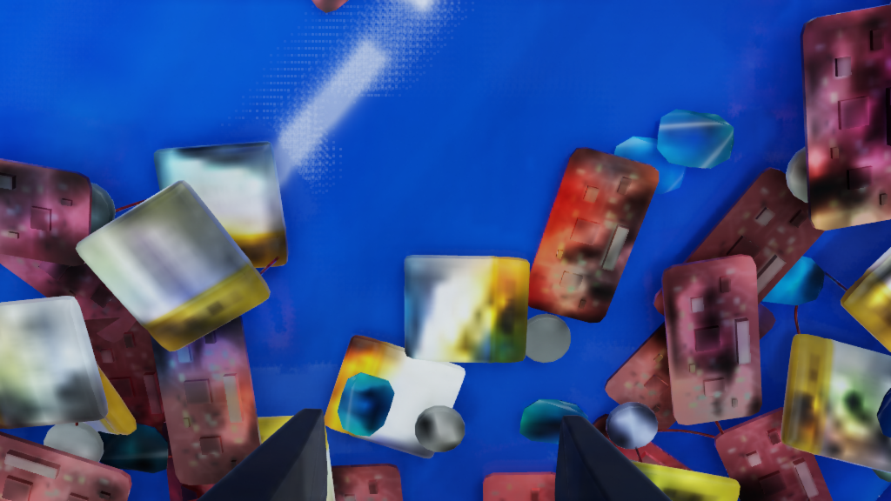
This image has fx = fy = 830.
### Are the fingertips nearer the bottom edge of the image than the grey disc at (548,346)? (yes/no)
Yes.

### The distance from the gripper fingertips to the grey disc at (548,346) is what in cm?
5.1

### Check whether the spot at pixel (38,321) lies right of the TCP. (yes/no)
No.

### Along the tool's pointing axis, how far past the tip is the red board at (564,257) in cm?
4.8

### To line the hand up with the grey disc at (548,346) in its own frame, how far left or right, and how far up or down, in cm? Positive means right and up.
[2.0, -1.3]

